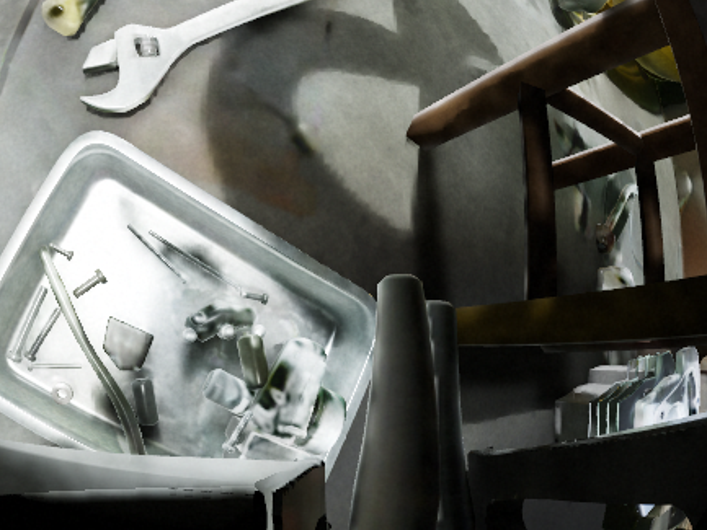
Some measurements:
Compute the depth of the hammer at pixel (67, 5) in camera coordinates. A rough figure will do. 23 cm.
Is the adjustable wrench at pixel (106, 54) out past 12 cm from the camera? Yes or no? Yes
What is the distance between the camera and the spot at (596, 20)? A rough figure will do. Roughly 21 cm from the viewpoint.
